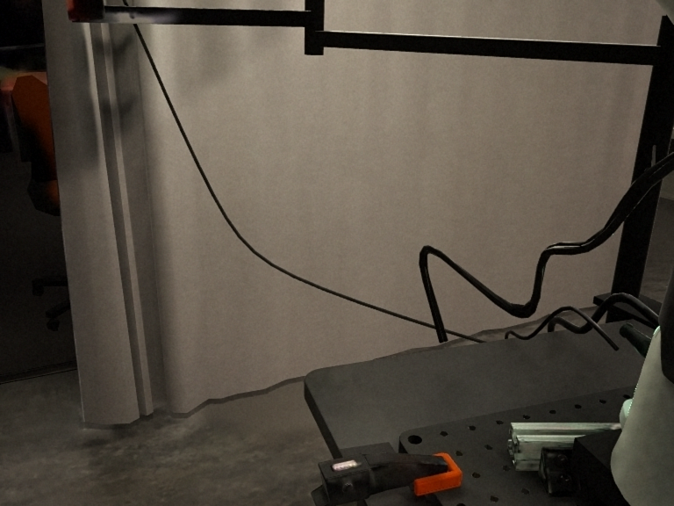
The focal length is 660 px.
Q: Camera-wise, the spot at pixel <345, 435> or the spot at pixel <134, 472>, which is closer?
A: The spot at pixel <345, 435>
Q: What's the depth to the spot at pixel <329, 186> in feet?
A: 7.3 ft
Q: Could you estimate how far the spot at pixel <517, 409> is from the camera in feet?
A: 1.8 ft
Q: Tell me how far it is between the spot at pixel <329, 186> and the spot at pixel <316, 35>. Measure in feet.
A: 4.5 ft
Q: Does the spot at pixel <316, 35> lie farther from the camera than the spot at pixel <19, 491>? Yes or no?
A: No
